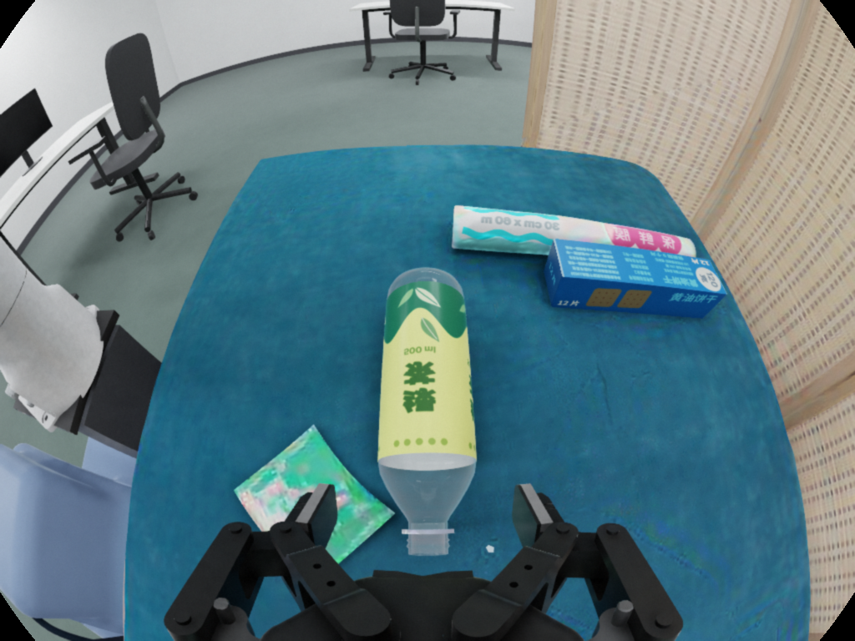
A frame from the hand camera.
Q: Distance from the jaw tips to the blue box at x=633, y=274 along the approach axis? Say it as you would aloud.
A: Fifteen centimetres.
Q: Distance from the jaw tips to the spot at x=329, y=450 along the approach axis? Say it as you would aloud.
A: Ten centimetres.
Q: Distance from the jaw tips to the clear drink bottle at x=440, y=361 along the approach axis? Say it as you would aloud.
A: Eight centimetres.
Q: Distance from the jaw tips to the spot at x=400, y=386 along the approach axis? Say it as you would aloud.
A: Seven centimetres.
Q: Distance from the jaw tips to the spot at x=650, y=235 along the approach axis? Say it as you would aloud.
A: Eighteen centimetres.
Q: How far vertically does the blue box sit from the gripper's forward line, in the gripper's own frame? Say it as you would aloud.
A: Thirteen centimetres up.
